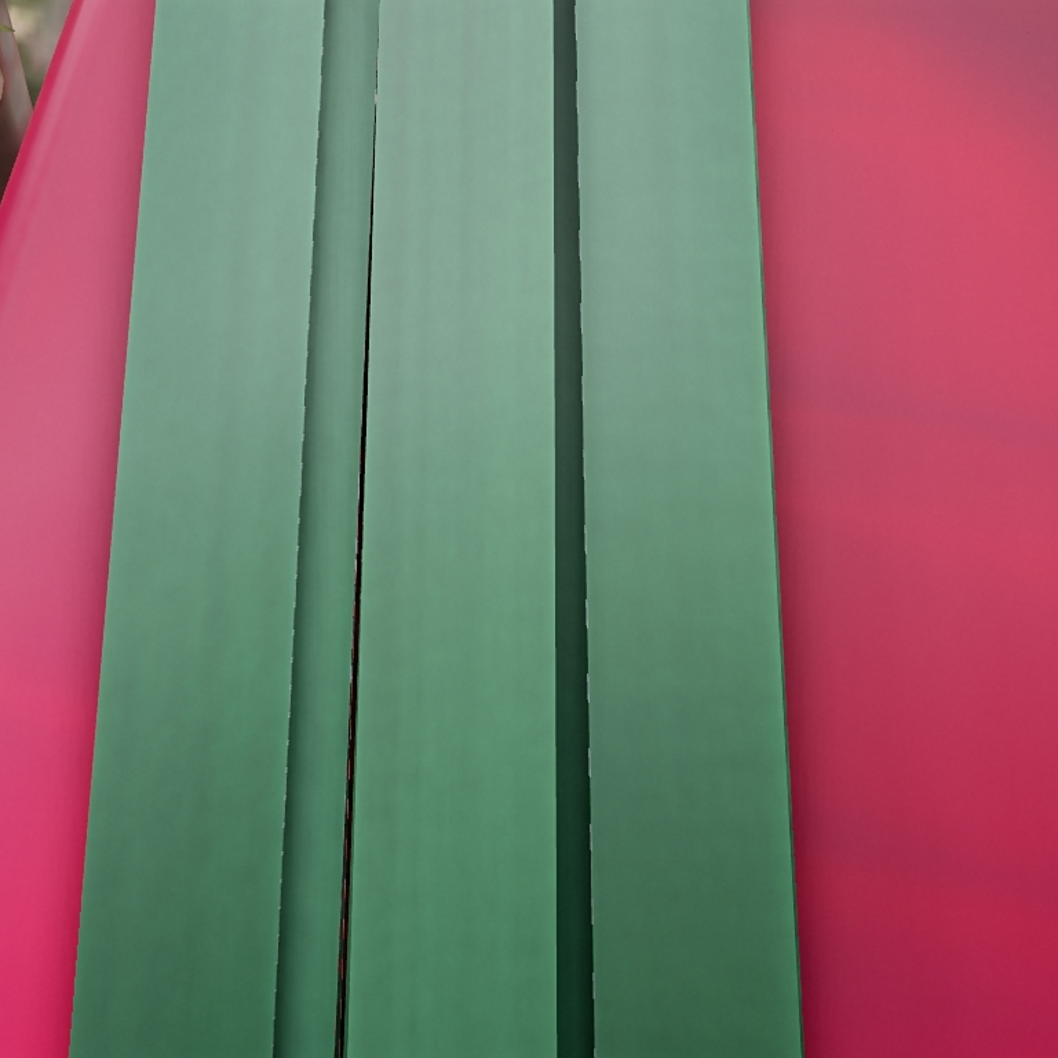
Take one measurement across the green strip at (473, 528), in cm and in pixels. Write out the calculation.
True span ≈ 1.6 cm
Opposite edges: (364, 528), (555, 528)
Span in pixels = 555 - 364 = 191 px
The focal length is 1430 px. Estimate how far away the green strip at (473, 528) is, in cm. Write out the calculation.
Depth = focal length · true span / span in pixels = 1430 · 1.6 / 191 = 12.0 cm
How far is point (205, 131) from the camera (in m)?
0.129
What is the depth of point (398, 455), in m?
0.119
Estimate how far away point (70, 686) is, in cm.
12.8
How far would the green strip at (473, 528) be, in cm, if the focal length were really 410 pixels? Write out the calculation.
Depth = focal length · true span / span in pixels = 410 · 1.6 / 191 = 3.4 cm
